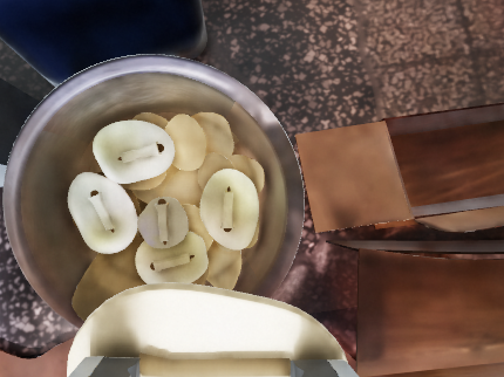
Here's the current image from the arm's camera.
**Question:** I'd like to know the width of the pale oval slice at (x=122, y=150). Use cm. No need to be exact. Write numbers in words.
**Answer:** eight centimetres

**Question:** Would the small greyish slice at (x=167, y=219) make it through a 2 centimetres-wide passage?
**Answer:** no

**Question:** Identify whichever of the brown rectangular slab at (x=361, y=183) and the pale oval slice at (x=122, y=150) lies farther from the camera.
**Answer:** the brown rectangular slab

